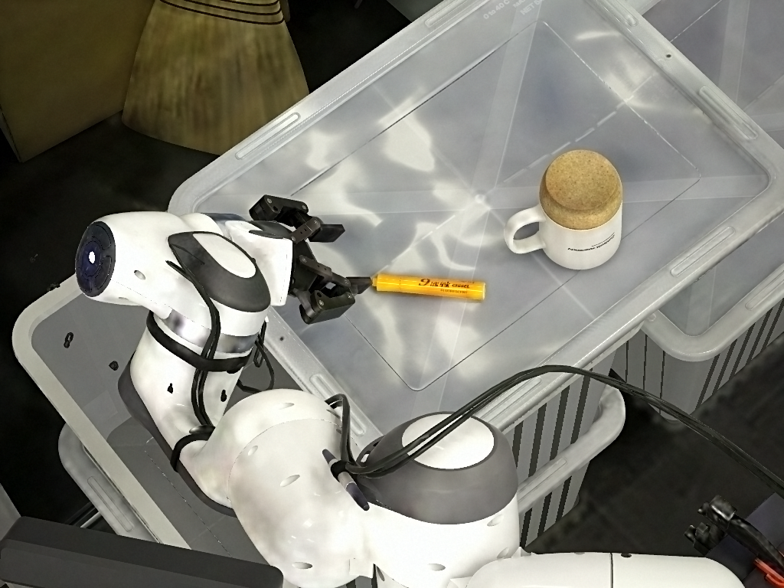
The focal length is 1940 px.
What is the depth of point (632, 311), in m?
2.053
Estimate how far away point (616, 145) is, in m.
2.163
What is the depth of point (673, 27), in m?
2.609
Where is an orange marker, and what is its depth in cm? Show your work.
Pixel: (413, 283)
Endpoints: (399, 283), (485, 291)
Apparent size = sqrt((485 - 399)**2 + (291 - 283)**2) = 86 px
Actual size ~ 9.2 cm
Depth = focal length * actual size / apparent size = 1940 * 9.2 / 86 = 207.5 cm
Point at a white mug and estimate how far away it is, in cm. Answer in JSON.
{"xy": [580, 204], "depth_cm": 199.5}
